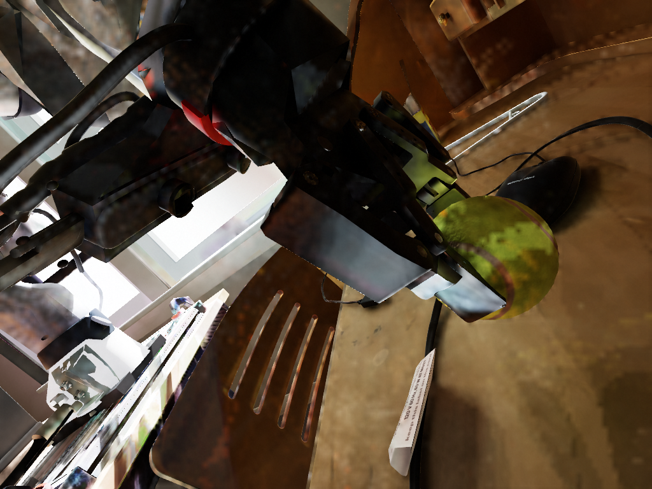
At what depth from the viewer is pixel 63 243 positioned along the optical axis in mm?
135

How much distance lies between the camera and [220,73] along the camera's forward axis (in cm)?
12.2

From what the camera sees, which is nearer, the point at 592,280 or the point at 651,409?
the point at 651,409

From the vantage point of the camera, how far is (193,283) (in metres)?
1.280

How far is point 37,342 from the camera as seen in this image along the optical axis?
0.568m

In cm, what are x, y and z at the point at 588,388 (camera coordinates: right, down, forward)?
(12.5, 6.9, 15.2)

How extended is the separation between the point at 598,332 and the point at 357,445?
6.20 inches

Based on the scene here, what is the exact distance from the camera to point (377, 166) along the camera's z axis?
13.0 centimetres

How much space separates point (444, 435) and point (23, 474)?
27.62 inches

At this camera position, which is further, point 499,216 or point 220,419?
point 220,419

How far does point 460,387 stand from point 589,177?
22.1 cm

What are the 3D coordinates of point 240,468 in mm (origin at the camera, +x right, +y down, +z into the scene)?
(-94, 246, 349)

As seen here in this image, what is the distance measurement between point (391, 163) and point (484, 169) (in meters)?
0.362

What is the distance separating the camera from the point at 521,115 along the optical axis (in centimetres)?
50.0

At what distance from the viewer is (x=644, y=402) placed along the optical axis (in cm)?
13.5

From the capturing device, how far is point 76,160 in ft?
0.526

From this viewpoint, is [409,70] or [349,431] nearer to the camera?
[349,431]
